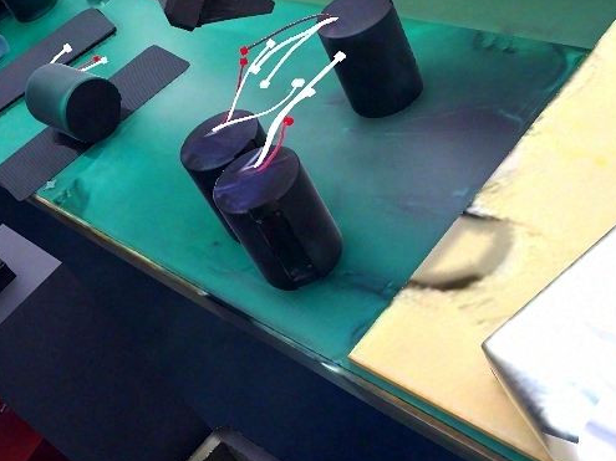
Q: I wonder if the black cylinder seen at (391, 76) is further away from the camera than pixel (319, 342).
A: yes
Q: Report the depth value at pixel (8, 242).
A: 967 millimeters
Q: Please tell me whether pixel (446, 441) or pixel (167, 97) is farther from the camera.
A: pixel (167, 97)
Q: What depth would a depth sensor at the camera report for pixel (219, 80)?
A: 1018 millimeters
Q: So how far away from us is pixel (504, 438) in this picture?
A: 569 millimeters
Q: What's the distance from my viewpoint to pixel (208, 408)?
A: 1692 millimeters
